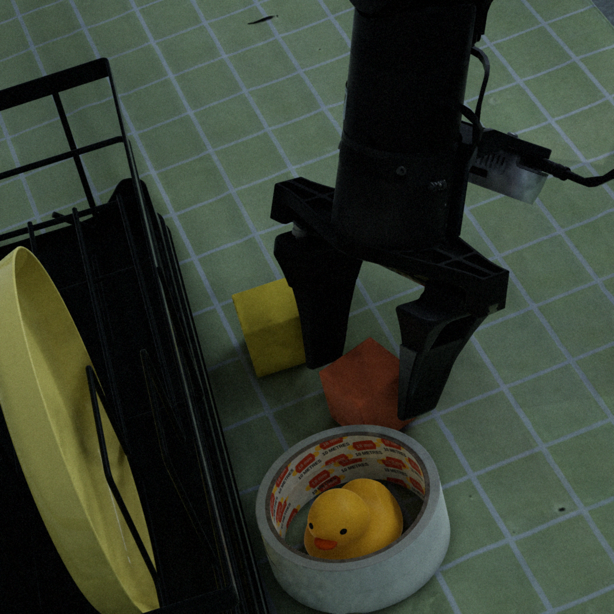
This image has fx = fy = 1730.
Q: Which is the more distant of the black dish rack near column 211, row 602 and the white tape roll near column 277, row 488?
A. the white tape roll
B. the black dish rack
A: A. the white tape roll
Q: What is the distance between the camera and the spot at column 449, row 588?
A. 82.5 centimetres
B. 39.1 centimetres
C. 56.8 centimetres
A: A. 82.5 centimetres
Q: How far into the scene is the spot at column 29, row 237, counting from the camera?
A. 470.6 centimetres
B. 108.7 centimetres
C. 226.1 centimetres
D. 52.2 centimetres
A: B. 108.7 centimetres
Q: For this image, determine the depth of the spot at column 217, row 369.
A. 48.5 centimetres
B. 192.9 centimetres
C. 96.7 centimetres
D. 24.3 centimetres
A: C. 96.7 centimetres
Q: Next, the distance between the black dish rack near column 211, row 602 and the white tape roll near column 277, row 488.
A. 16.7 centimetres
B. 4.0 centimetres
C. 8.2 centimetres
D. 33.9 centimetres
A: A. 16.7 centimetres
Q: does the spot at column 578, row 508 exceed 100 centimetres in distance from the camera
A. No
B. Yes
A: A. No
